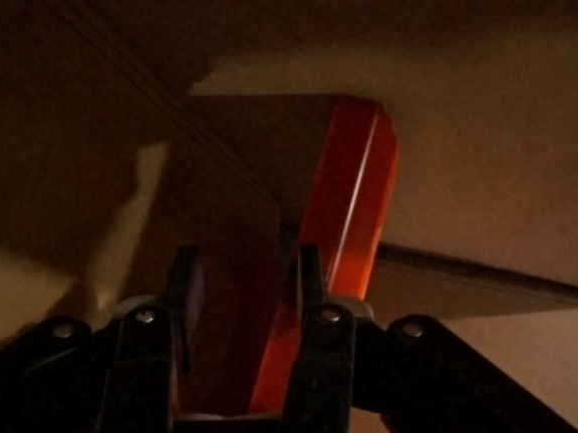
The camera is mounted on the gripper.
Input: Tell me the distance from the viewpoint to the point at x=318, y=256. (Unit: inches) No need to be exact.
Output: 7 inches
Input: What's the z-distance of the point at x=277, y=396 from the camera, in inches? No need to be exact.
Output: 7 inches
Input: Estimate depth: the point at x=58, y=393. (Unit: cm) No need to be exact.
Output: 13 centimetres
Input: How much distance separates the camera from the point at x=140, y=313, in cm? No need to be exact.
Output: 13 centimetres
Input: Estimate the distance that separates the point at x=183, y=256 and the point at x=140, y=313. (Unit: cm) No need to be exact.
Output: 4 centimetres
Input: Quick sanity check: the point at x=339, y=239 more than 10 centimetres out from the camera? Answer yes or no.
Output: yes
